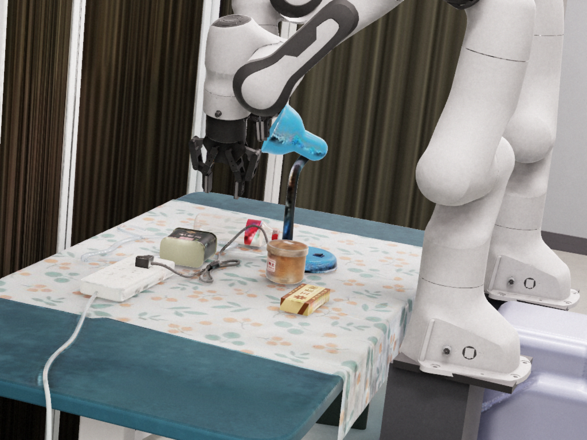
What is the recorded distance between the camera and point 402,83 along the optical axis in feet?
12.956

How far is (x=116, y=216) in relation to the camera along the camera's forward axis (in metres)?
3.112

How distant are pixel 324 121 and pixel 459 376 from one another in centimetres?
188.5

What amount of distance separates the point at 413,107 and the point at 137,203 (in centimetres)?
113.9

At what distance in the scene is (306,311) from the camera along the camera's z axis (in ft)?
7.719

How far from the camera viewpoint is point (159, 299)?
7.752 ft

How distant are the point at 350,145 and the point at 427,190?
1920mm

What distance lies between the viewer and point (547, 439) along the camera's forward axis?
231.4 cm

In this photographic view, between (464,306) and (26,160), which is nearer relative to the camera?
(464,306)

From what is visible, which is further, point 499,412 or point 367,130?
point 367,130

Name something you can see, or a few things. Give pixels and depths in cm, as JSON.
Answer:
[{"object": "thin translucent tubing", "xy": [122, 242], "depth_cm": 268.6}, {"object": "brown food container", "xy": [281, 272], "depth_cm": 252.4}, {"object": "blue desk lamp", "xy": [288, 129], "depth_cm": 261.9}, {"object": "white power strip", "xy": [124, 276], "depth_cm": 238.5}, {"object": "luncheon meat can", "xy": [183, 254], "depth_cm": 257.9}]

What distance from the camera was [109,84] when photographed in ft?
9.752

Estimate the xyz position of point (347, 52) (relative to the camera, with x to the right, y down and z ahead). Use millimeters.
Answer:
(163, -504, 3870)

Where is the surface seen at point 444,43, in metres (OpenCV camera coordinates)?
(0.464, -0.541, 3.954)

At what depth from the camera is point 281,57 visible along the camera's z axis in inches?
84.40

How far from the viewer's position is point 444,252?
6.944ft

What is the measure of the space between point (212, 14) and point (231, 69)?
1.059 metres

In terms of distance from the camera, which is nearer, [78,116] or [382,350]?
[382,350]
